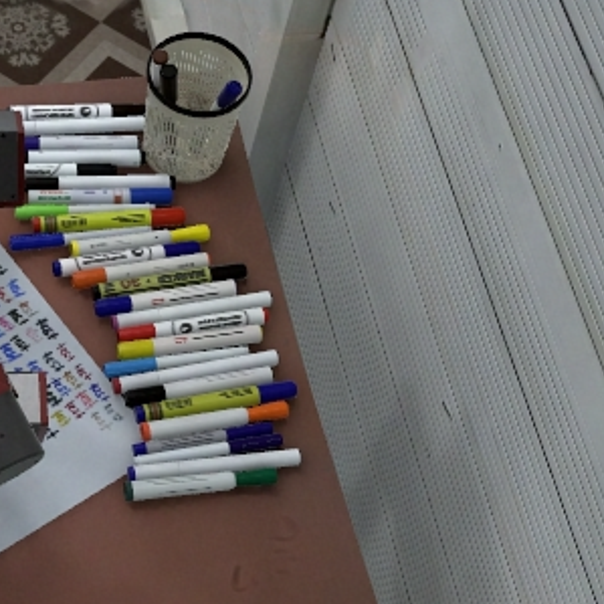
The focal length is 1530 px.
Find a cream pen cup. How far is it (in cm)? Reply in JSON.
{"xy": [225, 120], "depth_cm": 142.1}
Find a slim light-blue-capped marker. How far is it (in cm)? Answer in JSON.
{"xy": [152, 366], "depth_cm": 137.9}
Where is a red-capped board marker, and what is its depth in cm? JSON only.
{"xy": [237, 320], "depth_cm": 140.8}
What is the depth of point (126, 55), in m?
2.602
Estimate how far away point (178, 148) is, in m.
1.452
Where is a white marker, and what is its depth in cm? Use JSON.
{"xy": [192, 465], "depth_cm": 132.7}
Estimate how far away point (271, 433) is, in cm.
135.9
